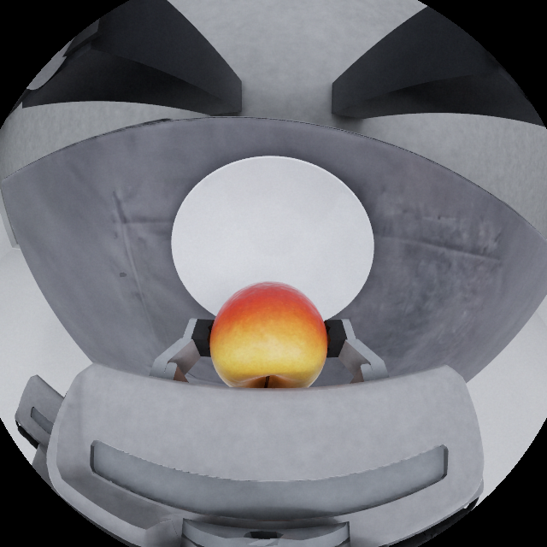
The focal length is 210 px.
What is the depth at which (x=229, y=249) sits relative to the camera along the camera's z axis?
0.594 feet

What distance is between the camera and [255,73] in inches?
22.68

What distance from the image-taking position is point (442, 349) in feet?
0.954

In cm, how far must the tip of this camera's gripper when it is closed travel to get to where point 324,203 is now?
9.5

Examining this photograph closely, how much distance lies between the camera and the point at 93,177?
0.140 meters

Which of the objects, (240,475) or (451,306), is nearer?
(240,475)

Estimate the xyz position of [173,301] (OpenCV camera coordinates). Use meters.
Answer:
(-0.118, 0.033, 0.230)

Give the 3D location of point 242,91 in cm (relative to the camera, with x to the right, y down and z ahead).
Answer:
(-12.5, -72.6, 62.8)

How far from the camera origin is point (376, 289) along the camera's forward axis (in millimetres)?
208

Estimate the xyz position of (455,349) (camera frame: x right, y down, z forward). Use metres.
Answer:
(0.359, 0.150, 0.294)

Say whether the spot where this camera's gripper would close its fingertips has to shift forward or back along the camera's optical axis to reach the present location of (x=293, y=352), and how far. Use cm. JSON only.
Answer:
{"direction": "back", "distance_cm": 3.8}

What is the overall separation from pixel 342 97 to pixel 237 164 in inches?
26.89

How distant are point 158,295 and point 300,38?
101.9cm

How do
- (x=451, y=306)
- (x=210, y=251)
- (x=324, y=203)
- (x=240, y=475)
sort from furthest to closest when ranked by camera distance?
1. (x=451, y=306)
2. (x=210, y=251)
3. (x=324, y=203)
4. (x=240, y=475)

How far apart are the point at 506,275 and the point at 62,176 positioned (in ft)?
1.979

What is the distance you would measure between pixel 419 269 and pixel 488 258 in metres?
0.124

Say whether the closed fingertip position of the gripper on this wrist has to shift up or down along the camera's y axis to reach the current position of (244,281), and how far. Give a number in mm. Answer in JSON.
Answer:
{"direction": "up", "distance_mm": 24}

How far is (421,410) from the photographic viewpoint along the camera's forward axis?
0.198 feet

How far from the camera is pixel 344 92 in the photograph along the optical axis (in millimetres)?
476

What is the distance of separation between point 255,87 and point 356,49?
0.468 meters

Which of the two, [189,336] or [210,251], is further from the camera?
[210,251]

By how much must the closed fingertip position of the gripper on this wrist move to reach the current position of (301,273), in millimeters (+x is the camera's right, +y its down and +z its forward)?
(28, -32, 66)

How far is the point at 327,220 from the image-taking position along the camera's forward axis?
159 mm

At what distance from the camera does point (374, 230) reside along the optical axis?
0.553ft

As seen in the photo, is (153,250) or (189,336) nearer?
(189,336)

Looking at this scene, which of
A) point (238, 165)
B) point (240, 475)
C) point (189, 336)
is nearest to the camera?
point (240, 475)

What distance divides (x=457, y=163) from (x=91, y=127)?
6.312ft
